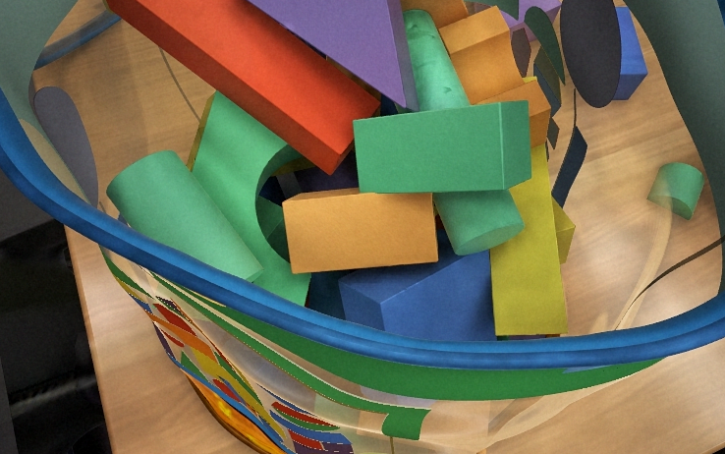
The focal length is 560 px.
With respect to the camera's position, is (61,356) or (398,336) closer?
(398,336)

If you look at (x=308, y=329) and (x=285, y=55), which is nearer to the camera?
(x=308, y=329)

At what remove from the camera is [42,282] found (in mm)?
938

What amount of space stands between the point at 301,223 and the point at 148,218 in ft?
0.229

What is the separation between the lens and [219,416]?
15.08 inches

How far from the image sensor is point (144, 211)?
0.251 metres

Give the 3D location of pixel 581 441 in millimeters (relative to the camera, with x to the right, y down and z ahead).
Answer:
(153, 150, 389)

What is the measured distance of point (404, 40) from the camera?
273 mm

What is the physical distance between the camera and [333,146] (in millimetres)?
271

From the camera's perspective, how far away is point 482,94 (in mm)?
322

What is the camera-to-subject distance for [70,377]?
2.889 ft

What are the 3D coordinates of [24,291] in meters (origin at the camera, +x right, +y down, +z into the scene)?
(-0.563, 0.107, 0.932)

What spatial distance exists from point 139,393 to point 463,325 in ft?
0.788

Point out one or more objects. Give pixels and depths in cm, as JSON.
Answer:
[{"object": "orange brick", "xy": [384, 228], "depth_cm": 27.0}]

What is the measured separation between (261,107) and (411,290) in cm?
11.9

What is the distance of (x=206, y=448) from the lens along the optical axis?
14.97 inches

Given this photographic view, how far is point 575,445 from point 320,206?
261 mm

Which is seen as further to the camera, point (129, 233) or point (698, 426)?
point (698, 426)
